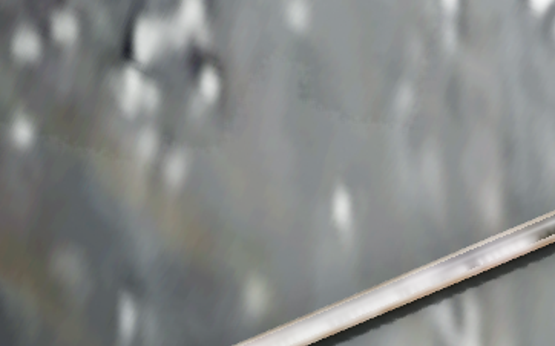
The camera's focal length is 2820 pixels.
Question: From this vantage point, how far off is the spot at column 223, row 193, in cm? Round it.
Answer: 44

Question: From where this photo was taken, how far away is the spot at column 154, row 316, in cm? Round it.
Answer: 44

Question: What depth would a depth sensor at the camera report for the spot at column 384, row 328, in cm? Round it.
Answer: 43

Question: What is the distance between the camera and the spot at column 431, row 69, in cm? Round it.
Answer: 44

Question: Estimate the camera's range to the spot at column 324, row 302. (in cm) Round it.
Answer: 44

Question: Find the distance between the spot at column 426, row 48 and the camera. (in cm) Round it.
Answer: 44

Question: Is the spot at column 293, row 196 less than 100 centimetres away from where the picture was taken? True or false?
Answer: true

